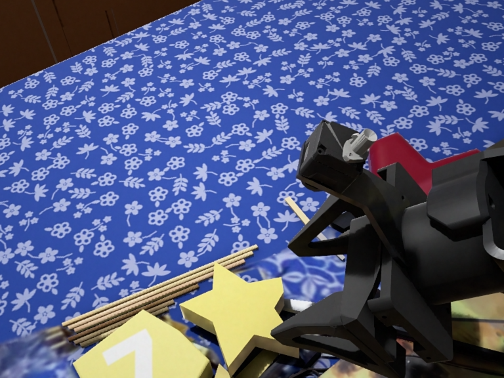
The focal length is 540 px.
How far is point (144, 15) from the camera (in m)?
1.529
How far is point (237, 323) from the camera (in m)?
0.393
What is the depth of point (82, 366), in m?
0.392
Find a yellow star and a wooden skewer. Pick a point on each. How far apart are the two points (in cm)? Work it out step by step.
Yellow star: at (237, 313), depth ≈ 39.9 cm
Wooden skewer: at (148, 296), depth ≈ 45.1 cm
Gap across the image ≈ 7.3 cm
Depth gap = 45.1 - 39.9 = 5.2 cm
Distance = √(gap across the image² + depth gap²) = √(7.3² + 5.2²) = 9.0 cm
